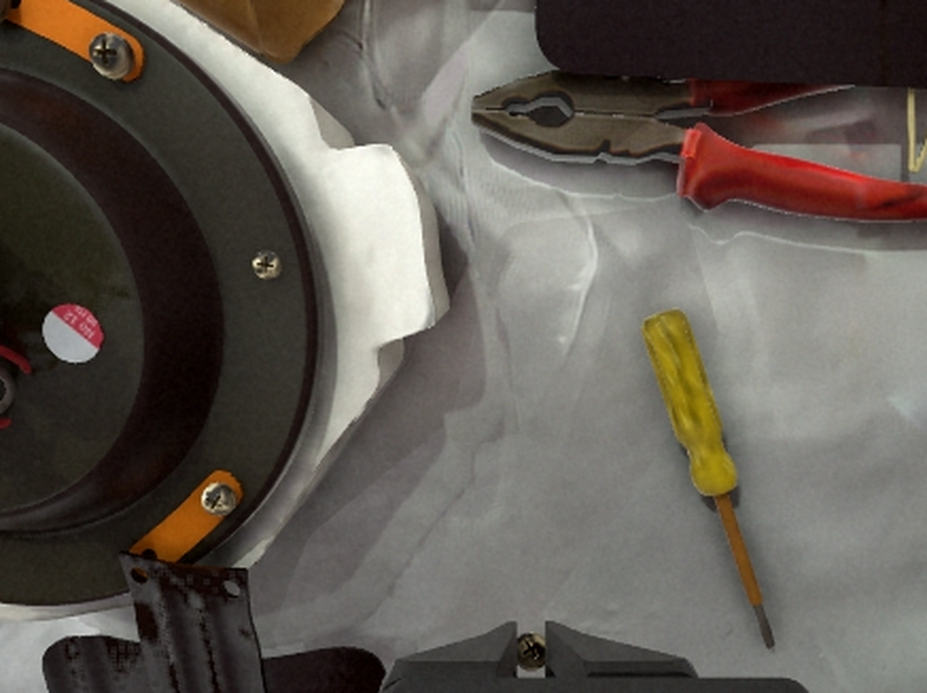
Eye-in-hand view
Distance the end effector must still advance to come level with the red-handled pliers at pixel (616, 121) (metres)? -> 0.064 m
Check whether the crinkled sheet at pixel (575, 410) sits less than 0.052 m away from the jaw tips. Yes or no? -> No
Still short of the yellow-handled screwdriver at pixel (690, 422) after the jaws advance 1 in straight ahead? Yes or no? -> Yes
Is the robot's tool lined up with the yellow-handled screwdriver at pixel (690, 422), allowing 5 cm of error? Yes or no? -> No
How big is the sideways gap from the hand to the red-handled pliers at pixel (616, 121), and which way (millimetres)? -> 31 mm to the right
